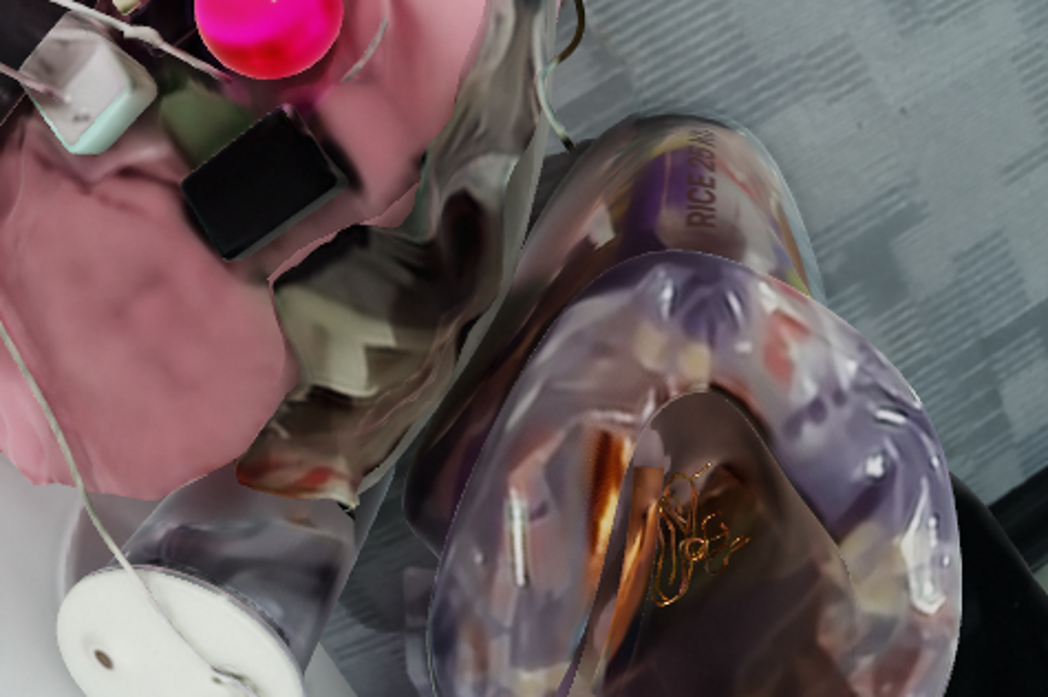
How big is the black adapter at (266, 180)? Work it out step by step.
Real size: about 5.6 cm
Edge pixels: (203, 227), (317, 143)
Size in the image = sqrt((317 - 203)^2 + (227 - 143)^2) = 142 px
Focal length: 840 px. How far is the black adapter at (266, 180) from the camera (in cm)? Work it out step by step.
Distance from the camera = focal length * real size / size in the image = 840 * 5.6 / 142 = 33.1 cm
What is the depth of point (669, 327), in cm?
30.4
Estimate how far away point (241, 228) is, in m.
0.317
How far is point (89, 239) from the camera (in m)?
0.319
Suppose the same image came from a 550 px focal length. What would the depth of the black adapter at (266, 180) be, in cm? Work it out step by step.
Distance from the camera = focal length * real size / size in the image = 550 * 5.6 / 142 = 21.7 cm
